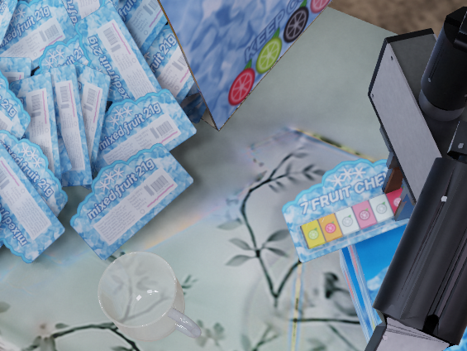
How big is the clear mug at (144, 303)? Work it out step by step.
Actual size ≈ 10.3 cm
Opposite edges: (122, 255), (160, 339)
Size in the image = √((160 - 122)² + (339 - 255)²) = 92 px
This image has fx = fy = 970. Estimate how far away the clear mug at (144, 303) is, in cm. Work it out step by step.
Distance = focal length · actual size / size in the image = 970 · 10.3 / 92 = 108.6 cm
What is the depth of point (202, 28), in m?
1.058
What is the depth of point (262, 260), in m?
1.149
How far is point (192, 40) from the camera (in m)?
1.054
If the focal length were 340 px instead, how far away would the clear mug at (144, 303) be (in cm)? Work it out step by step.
Distance = focal length · actual size / size in the image = 340 · 10.3 / 92 = 38.1 cm
